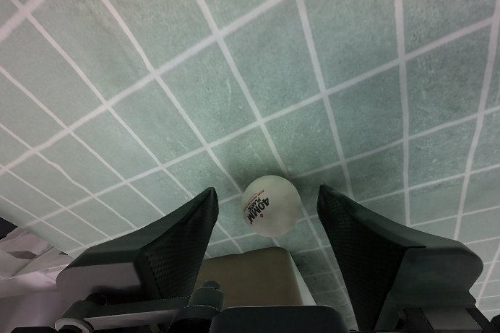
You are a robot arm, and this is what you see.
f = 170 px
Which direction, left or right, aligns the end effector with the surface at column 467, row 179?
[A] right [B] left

A

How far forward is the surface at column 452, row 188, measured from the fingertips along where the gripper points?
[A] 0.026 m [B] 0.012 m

B

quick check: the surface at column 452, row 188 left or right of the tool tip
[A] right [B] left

A

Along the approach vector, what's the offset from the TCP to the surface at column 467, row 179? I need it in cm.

1.0 cm

